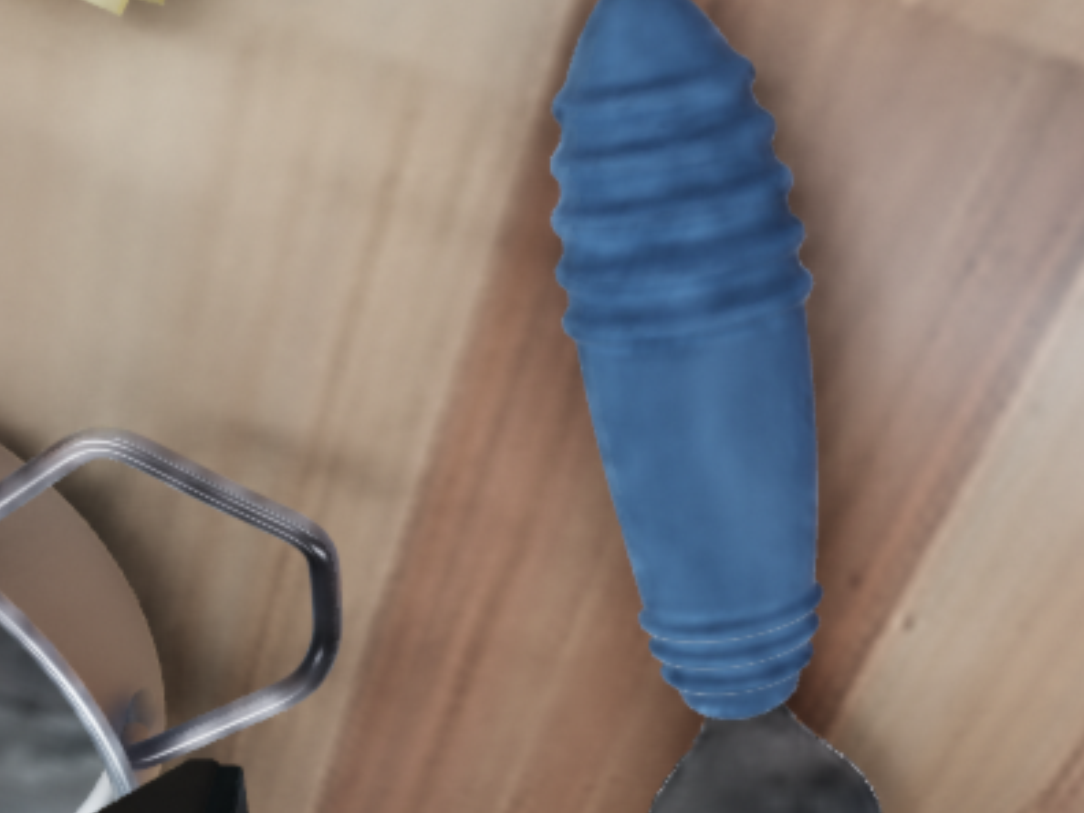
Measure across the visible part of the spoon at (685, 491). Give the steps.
Physical size ≈ 2.1 cm
Edge pixels: (613, 501), (818, 474)
Size in the image = √((818 − 613)² + (501 − 474)²) = 207 px
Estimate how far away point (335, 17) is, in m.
0.123
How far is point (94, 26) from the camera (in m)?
0.123
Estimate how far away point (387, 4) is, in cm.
12.2
